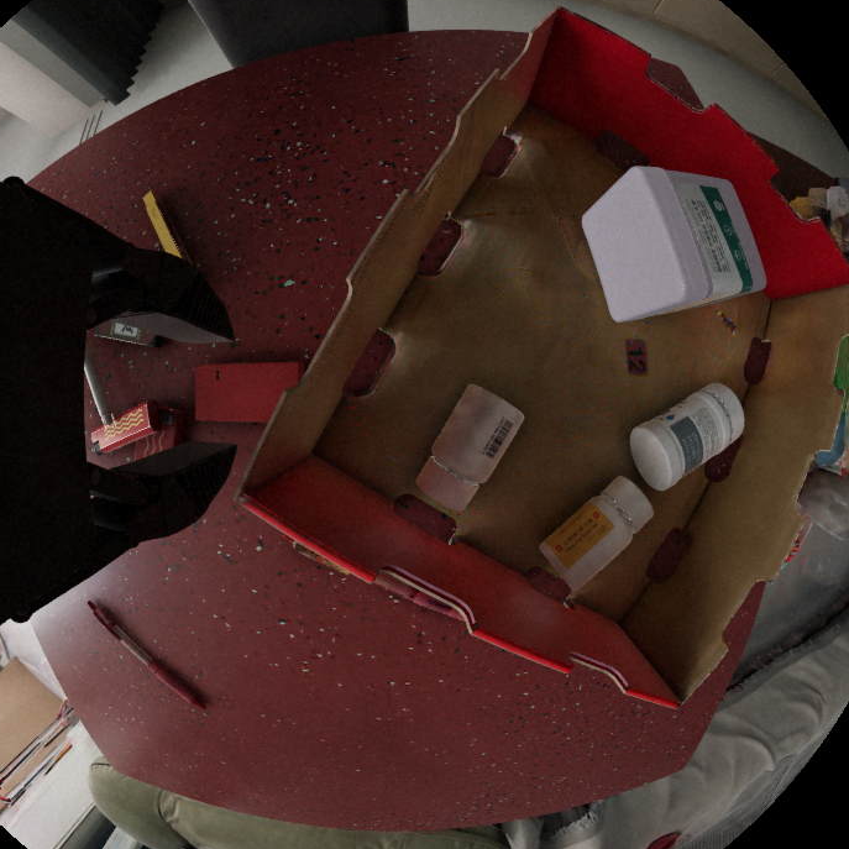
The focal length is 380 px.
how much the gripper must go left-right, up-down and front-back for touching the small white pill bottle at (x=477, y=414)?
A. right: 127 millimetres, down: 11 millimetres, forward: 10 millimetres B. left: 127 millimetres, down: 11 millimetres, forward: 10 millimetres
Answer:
A. right: 127 millimetres, down: 11 millimetres, forward: 10 millimetres
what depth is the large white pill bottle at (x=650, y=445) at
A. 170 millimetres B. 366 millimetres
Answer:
A. 170 millimetres
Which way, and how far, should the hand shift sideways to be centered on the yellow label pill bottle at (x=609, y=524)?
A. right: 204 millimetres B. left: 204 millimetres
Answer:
A. right: 204 millimetres
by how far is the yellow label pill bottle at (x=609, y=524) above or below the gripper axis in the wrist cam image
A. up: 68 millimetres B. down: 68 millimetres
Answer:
B. down: 68 millimetres
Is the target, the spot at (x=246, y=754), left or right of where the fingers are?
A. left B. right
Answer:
A. left
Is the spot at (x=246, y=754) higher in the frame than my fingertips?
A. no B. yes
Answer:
A. no
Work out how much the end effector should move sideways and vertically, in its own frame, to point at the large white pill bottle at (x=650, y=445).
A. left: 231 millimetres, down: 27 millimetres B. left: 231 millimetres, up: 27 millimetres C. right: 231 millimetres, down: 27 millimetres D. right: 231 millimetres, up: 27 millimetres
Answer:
C. right: 231 millimetres, down: 27 millimetres
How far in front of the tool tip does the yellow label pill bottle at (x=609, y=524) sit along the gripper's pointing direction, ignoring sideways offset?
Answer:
8 millimetres.
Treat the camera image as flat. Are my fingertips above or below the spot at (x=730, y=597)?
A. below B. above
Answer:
B. above
